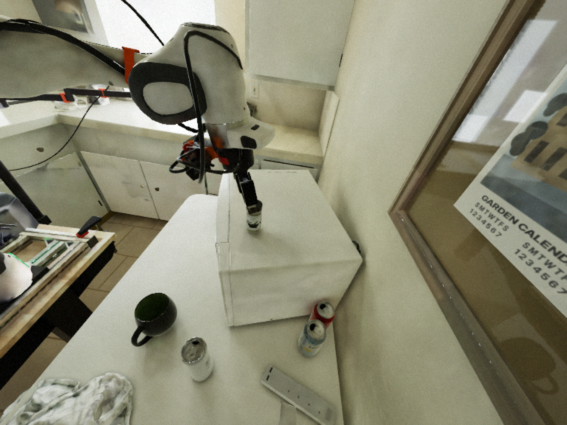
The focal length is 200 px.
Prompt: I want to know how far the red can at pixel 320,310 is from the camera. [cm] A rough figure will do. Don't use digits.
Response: Sixty-three centimetres

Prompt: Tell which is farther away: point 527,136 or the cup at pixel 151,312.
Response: The cup at pixel 151,312

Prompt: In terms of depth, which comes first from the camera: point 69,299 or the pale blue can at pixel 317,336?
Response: The pale blue can at pixel 317,336

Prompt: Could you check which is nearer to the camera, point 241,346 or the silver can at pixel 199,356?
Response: The silver can at pixel 199,356

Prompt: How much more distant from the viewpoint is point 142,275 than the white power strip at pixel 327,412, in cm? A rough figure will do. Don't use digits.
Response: Twenty-six centimetres

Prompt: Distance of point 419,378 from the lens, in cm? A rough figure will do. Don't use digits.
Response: Thirty-two centimetres

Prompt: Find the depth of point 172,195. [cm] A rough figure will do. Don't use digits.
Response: One hundred seventy-five centimetres

